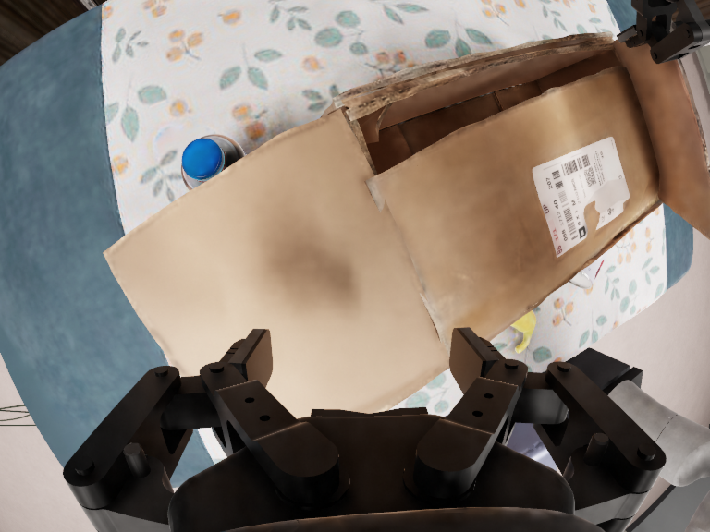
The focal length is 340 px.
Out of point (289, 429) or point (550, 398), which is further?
point (550, 398)

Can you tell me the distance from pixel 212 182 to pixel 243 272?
0.175 feet

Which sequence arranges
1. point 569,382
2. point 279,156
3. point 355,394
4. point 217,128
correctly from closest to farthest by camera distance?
point 569,382
point 279,156
point 355,394
point 217,128

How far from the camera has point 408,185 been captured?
202mm

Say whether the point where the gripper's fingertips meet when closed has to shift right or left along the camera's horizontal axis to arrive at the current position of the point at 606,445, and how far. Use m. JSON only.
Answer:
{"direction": "right", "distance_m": 0.057}

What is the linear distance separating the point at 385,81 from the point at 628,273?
56.8cm

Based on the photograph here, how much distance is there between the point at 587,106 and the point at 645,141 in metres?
0.12

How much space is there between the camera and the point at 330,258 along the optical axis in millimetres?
193

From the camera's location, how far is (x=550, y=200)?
232 mm

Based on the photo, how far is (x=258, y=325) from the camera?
0.19 meters

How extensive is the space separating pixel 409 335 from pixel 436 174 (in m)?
0.10

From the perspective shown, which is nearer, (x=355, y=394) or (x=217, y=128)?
(x=355, y=394)

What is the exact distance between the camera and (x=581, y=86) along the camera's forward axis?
0.740 feet

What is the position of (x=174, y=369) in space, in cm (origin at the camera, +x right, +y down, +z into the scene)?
(-5.9, 3.4, 9.8)

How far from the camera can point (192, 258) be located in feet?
0.57

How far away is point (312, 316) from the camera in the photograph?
0.19 meters

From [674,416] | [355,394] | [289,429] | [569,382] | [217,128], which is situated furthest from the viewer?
[674,416]

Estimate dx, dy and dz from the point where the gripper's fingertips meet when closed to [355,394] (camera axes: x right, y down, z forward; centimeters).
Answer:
(-0.3, 4.6, 5.5)

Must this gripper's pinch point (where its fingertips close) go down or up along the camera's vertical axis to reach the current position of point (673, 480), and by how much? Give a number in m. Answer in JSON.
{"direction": "down", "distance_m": 0.310}

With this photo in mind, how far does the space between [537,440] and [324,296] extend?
1.847 feet

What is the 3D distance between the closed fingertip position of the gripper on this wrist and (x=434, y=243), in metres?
0.09

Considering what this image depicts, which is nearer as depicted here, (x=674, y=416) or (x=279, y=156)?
(x=279, y=156)

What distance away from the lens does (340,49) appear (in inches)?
13.64

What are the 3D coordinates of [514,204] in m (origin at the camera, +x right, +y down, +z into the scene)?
(0.115, -0.044, 0.225)

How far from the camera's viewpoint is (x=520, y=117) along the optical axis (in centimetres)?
21.4

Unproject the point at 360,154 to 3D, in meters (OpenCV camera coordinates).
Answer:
(0.003, -0.067, 0.196)

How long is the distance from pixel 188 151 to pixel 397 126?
0.763 ft
